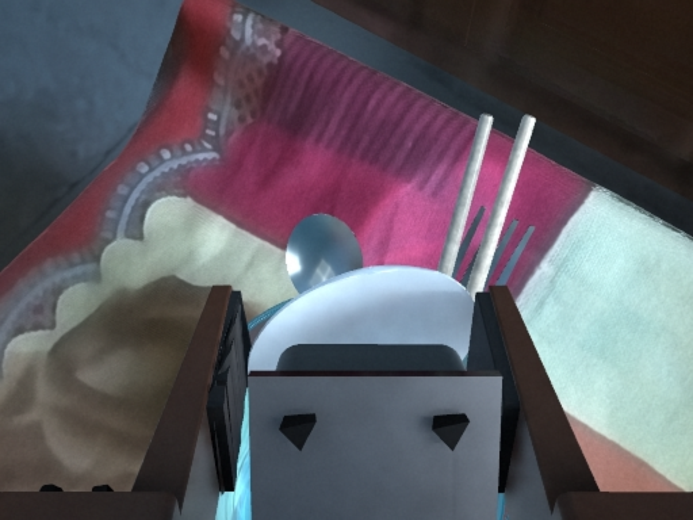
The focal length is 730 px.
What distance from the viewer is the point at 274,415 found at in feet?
0.255

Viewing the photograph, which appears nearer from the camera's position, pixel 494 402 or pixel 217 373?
pixel 494 402

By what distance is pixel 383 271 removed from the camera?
149 millimetres

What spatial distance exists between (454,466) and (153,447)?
63mm

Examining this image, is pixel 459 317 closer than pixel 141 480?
No

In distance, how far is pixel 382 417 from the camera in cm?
7.8

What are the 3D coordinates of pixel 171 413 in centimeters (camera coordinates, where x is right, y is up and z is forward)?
(-3.1, -2.7, 12.9)

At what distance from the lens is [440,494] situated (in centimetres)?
7.9

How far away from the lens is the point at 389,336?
7.29 inches

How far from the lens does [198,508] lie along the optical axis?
0.126 m

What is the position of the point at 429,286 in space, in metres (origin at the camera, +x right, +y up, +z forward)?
(0.019, -0.006, 0.163)

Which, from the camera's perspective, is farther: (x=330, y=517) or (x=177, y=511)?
(x=177, y=511)

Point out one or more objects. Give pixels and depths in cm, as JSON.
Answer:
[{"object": "chopstick", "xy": [496, 221], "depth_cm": 26.8}, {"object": "steel fork", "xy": [504, 272], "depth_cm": 29.1}]

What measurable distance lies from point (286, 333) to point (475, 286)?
0.423ft

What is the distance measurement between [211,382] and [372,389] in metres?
0.068

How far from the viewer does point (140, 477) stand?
118mm

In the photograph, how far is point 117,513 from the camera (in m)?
0.106

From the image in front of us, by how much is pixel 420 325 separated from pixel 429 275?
2.9 cm
